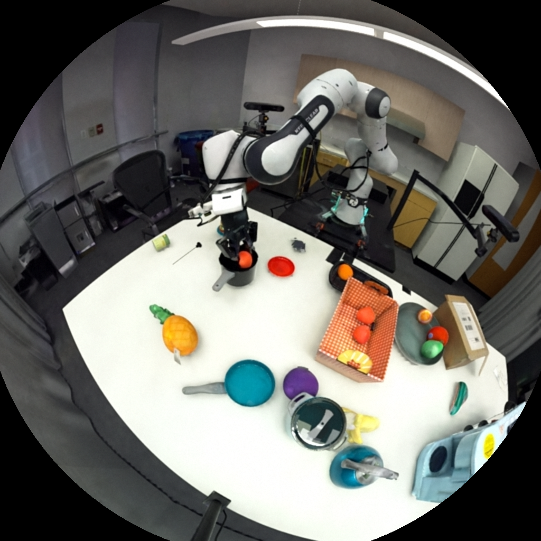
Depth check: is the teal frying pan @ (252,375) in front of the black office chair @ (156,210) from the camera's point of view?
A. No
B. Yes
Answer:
B
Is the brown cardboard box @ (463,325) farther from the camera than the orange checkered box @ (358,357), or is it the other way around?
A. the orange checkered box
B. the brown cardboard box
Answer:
B
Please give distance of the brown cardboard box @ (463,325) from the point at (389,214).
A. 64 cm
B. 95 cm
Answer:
B
